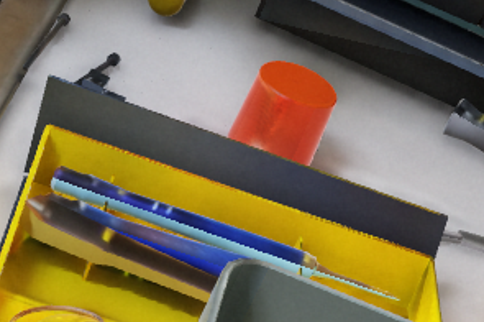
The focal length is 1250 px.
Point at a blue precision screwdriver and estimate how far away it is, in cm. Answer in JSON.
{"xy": [309, 266], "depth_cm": 42.6}
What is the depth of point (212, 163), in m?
0.445
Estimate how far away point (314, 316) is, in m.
0.257
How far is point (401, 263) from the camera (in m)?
0.449
